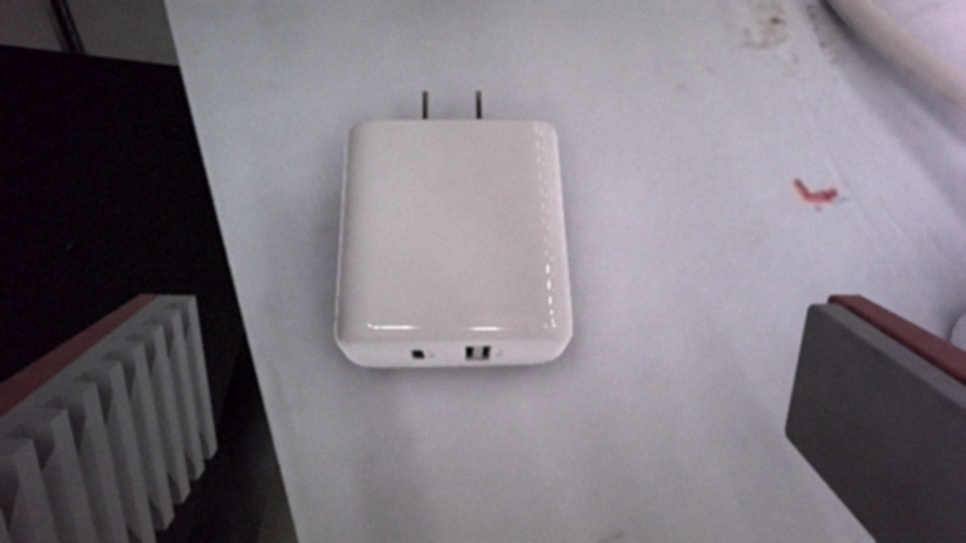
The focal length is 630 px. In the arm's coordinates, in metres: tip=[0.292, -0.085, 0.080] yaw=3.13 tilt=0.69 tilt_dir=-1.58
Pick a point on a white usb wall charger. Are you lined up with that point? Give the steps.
White usb wall charger: pixel (457, 282)
Going straight down, the gripper lands at: (485, 434)
Error right in the picture ≈ -0.006 m
Error up in the picture ≈ 0.026 m
Picture right, in the arm's axes = (cos(yaw), sin(yaw)) = (cos(3.13), sin(3.13)) = (-1.000, 0.012)
Picture up, in the arm's axes = (-sin(yaw), cos(yaw)) = (-0.012, -1.000)
Move = error right · picture right + error up · picture up = -0.006 · (-1.000, 0.012) + 0.026 · (-0.012, -1.000) = (0.006, -0.026) m
Goal = tip + move = (0.292, -0.085) + (0.006, -0.026) = (0.298, -0.111) m
Distance to move = √(0.006² + (-0.026)²) = 0.027 m
Lined up (within 0.02 m)? 0.027 ≥ 0.02, so no
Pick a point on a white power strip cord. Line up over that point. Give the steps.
White power strip cord: pixel (860, 11)
Going straight down, the gripper lands at: (485, 434)
Error right in the picture ≈ 0.105 m
Error up in the picture ≈ 0.112 m
Picture right, in the arm's axes = (cos(yaw), sin(yaw)) = (cos(3.13), sin(3.13)) = (-1.000, 0.012)
Picture up, in the arm's axes = (-sin(yaw), cos(yaw)) = (-0.012, -1.000)
Move = error right · picture right + error up · picture up = 0.105 · (-1.000, 0.012) + 0.112 · (-0.012, -1.000) = (-0.106, -0.111) m
Goal = tip + move = (0.292, -0.085) + (-0.106, -0.111) = (0.186, -0.196) m
Distance to move = √((-0.106)² + (-0.111)²) = 0.153 m
Lined up before the move (within 0.02 m)? 0.153 ≥ 0.02, so no
